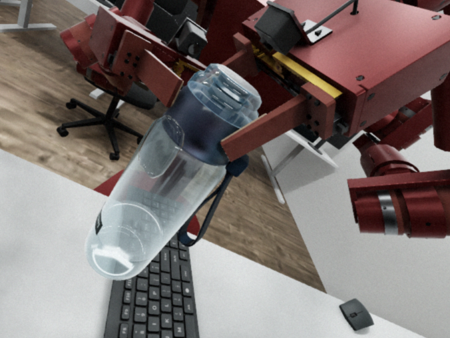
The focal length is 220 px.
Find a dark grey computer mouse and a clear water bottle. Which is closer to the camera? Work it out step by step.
Dark grey computer mouse: at (349, 313), depth ≈ 56.2 cm
Clear water bottle: at (123, 233), depth ≈ 21.6 cm
Compare the depths: 21.6 < 56.2
Closer: clear water bottle
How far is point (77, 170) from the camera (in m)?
1.394
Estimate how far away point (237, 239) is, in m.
1.782
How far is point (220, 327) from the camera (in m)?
0.362
